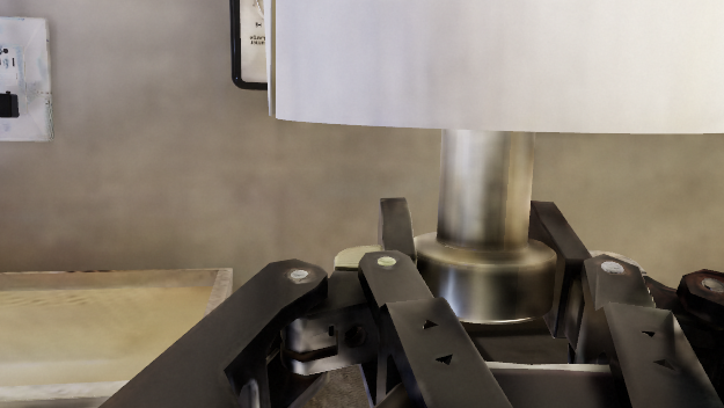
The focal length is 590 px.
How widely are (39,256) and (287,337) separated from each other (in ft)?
1.985

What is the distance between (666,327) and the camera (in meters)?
0.099

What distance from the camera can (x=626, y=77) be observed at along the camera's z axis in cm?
9.2

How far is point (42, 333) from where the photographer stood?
1.646ft

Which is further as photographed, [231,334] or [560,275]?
[560,275]

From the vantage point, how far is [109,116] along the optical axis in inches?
24.46

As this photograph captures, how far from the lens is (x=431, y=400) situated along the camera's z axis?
0.266 feet

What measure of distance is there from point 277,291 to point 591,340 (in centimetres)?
6.1

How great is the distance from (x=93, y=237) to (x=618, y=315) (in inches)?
24.77

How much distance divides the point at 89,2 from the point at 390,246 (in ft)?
1.921

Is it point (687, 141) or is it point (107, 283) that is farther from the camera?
point (687, 141)

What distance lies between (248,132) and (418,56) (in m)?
0.570

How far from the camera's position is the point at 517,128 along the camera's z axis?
9.2 cm

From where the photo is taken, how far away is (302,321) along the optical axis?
119mm

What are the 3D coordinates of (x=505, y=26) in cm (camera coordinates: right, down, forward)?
(2.2, -2.7, 9.0)

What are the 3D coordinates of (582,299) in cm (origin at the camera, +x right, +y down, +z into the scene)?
(4.8, 2.1, 12.8)

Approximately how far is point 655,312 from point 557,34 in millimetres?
51

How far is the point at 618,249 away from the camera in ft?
2.412

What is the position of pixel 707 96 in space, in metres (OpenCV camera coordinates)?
(0.058, -0.018, 0.099)

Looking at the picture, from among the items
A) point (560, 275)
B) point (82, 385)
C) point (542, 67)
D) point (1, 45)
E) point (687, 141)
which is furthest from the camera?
point (687, 141)

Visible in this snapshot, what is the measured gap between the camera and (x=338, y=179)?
668 millimetres

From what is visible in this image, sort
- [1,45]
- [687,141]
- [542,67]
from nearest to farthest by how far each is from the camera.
[542,67] → [1,45] → [687,141]

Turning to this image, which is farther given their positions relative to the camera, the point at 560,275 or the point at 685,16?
the point at 560,275
